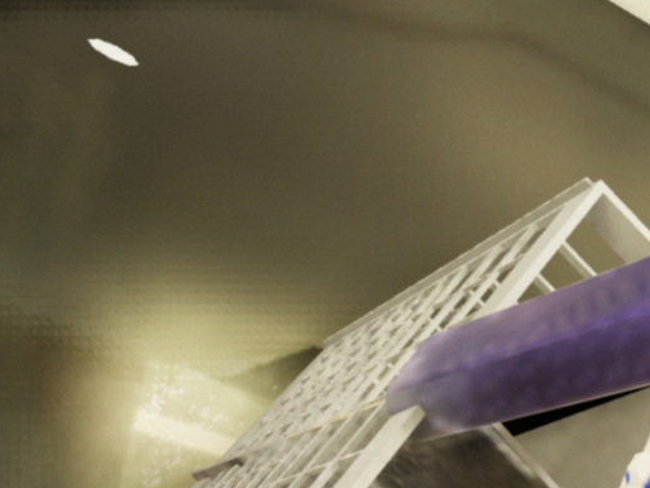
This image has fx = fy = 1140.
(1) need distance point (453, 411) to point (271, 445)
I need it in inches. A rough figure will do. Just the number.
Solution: 3
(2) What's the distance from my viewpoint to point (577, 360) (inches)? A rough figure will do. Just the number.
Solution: 7
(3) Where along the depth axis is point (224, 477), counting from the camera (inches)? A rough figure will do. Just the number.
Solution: 12
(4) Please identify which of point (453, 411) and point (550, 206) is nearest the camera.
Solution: point (453, 411)
